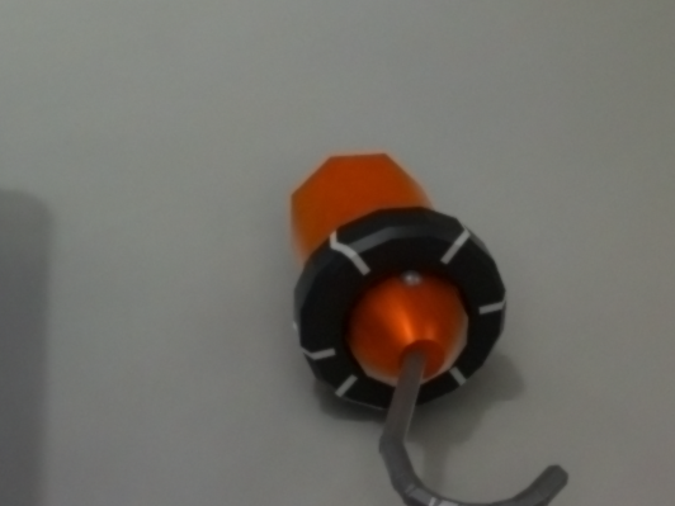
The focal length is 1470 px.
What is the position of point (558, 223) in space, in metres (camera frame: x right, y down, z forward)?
(0.055, -0.007, 0.364)

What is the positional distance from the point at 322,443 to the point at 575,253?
9.2cm

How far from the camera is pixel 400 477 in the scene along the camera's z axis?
244 mm

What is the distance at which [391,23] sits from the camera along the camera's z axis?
1.466ft

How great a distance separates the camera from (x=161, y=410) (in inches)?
11.86

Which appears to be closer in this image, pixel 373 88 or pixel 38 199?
pixel 38 199

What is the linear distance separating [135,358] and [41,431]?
1.14 inches

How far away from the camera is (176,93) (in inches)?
16.01

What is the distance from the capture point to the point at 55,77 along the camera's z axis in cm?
41.0

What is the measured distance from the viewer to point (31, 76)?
410mm

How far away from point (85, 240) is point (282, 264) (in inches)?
1.86

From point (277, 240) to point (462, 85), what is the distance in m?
0.093

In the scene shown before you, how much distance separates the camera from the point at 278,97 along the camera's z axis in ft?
1.338

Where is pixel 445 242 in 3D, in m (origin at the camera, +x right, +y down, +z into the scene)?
(0.021, -0.002, 0.284)

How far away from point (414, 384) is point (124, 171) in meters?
0.132

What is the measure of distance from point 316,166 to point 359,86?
0.144 ft

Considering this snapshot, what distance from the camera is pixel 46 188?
1.200 feet

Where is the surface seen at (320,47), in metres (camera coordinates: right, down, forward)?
(-0.005, -0.060, 0.432)

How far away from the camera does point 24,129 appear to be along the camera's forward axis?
1.271ft
